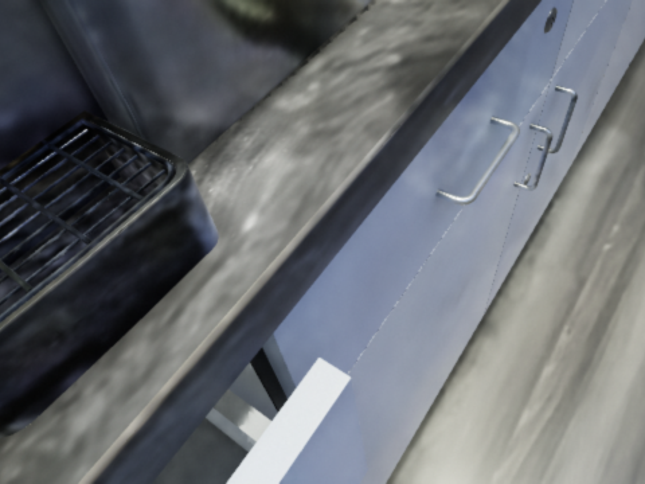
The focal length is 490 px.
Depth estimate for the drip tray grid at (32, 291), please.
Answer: about 0.163 m
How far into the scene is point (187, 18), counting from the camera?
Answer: about 0.222 m
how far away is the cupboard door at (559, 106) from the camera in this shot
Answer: about 0.730 m
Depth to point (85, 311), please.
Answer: about 0.179 m
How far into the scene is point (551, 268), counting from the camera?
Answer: about 1.195 m
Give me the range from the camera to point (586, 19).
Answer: about 0.620 m
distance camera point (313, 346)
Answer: about 0.313 m
